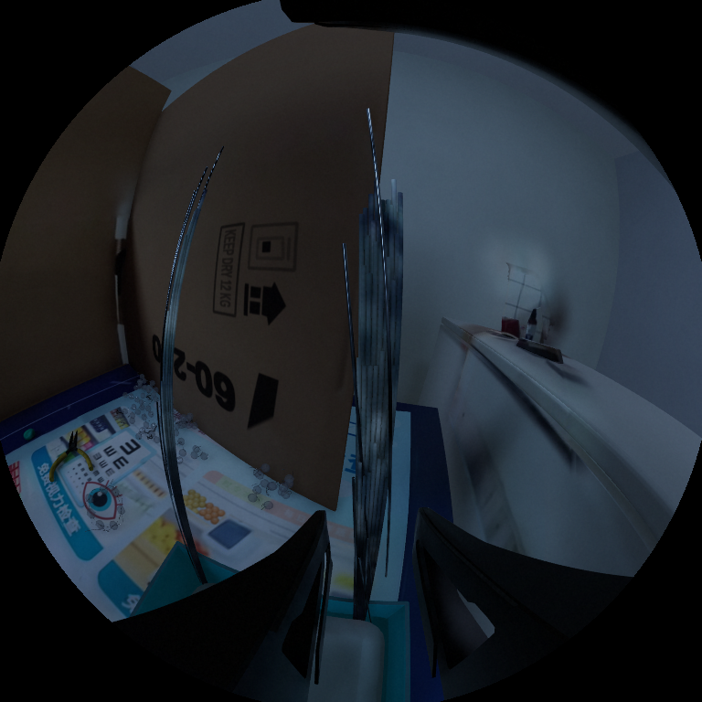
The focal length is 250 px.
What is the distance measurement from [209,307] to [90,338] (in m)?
0.451

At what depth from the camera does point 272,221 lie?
22.5 cm

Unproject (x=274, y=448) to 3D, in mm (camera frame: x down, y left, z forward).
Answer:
(125, 98, 295)

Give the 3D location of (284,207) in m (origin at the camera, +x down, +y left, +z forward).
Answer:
(-0.144, 0.067, 0.217)

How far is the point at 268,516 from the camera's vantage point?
251mm

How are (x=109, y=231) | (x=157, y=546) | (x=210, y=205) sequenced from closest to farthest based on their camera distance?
(x=157, y=546)
(x=210, y=205)
(x=109, y=231)

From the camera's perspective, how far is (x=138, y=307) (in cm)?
40.6

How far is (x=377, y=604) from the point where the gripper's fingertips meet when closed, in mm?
98

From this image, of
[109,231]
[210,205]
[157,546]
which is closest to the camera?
[157,546]

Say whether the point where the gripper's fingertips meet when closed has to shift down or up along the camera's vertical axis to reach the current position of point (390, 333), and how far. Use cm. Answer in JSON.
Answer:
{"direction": "up", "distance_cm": 6.6}

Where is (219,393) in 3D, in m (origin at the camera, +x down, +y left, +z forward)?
(0.060, 0.186, 0.317)

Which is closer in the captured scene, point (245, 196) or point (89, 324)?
point (245, 196)

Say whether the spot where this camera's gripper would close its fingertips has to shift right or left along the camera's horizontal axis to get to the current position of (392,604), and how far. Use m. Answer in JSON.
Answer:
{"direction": "right", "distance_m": 0.019}

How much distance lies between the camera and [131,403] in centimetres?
36.6

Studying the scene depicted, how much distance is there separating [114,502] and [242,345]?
0.285 meters

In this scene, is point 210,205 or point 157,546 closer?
point 157,546

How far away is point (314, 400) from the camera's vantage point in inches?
9.86

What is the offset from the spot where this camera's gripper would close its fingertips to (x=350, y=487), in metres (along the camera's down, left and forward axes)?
(0.139, 0.008, 0.257)

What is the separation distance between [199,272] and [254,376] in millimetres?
166

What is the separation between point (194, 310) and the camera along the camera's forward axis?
306 mm

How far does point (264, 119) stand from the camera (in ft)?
0.659

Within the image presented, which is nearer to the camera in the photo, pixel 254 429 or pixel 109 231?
pixel 254 429

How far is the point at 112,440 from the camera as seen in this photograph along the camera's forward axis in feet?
0.861

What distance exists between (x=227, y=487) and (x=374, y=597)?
232 mm

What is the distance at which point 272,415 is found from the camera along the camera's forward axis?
281 mm

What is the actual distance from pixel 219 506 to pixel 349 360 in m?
0.252

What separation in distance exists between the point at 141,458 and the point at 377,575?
366 millimetres
